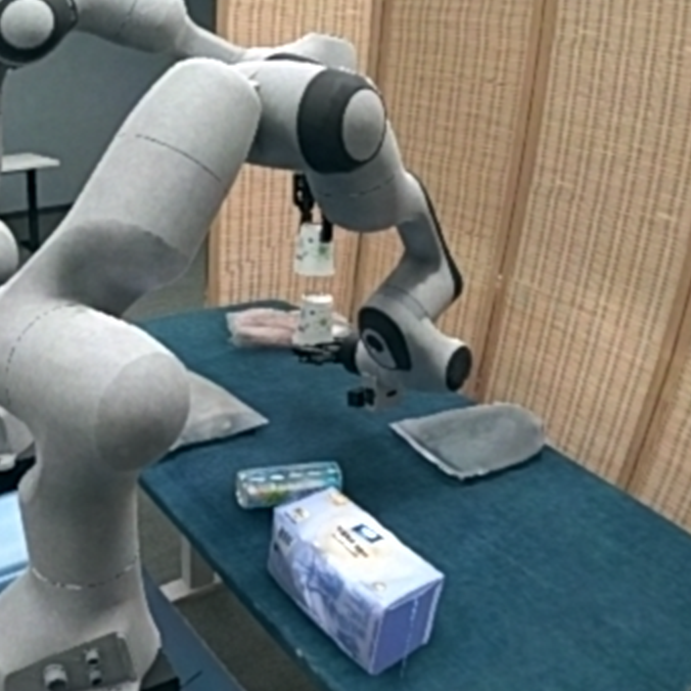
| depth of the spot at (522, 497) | 1.07 m. |
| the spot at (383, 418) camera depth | 1.27 m. |
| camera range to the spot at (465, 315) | 1.80 m. |
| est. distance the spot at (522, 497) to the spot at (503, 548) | 0.15 m. |
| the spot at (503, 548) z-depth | 0.94 m. |
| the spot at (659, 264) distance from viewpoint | 1.36 m. |
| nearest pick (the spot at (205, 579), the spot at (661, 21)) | The spot at (661, 21). |
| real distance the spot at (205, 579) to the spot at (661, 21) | 1.77 m. |
